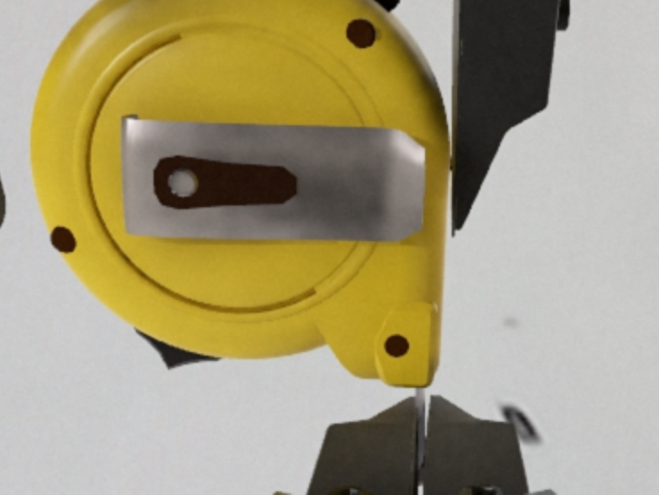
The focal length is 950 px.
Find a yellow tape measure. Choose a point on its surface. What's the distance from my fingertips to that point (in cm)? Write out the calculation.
Where the fingertips would meet: at (424, 399), depth ≈ 17.3 cm
Yellow tape measure: at (266, 167), depth ≈ 13.0 cm
Ahead = object depth - fingertip depth = 13.0 - 17.3 = -4.3 cm
Right of the fingertips ≈ -2.1 cm
Down from the fingertips ≈ -4.0 cm
Straight-line distance = sqrt(ahead^2 + right^2 + down^2) = sqrt((-4.3)^2 + (-2.1)^2 + (-4.0)^2) = 6.2 cm
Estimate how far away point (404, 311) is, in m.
0.141
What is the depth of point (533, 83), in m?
0.129
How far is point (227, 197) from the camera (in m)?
0.131
